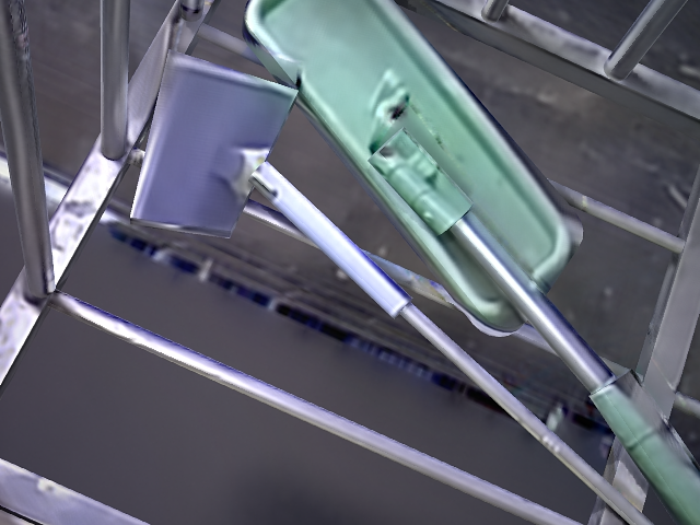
depth from camera for the spot at [182, 212]
[A] 140.1 cm
[B] 44.1 cm
[C] 249.6 cm
[D] 78.6 cm
[D]
What distance separates the spot at [538, 222] from the camera?
[A] 40.7 cm
[B] 10.0 cm
[C] 82.2 cm
[D] 20.2 cm
[C]
How far back from the lens is the green flat mop at pixel [498, 275]?
[A] 37.5 cm
[B] 79.3 cm
[B]
depth from camera for the light purple squeegee at pixel [221, 164]
[A] 52.8 cm
[B] 183.8 cm
[C] 80.1 cm
[D] 121.3 cm
[C]
distance camera the spot at [534, 245]
[A] 323.0 cm
[B] 204.1 cm
[C] 128.9 cm
[D] 81.5 cm
[D]
In this picture, how far from the camera is the spot at [537, 273]?
[A] 80.7 cm
[B] 146.4 cm
[A]
Along the viewing direction, how far away is the spot at [226, 236]?
[A] 79.6 cm
[B] 46.7 cm
[A]
